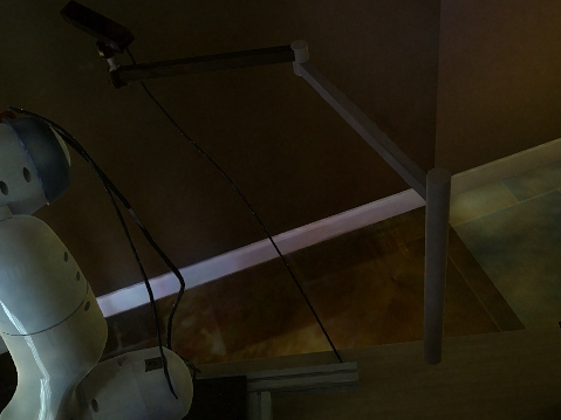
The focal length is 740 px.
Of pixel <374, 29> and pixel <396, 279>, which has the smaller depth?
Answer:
Pixel <374, 29>.
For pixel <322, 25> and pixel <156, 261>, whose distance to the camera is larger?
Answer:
Pixel <156, 261>.
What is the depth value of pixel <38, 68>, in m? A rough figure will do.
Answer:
About 1.8 m.
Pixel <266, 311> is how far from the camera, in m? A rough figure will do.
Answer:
About 2.4 m.
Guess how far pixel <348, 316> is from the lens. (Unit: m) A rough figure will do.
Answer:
About 2.4 m.
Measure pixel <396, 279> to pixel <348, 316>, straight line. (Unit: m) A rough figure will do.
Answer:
About 0.2 m.
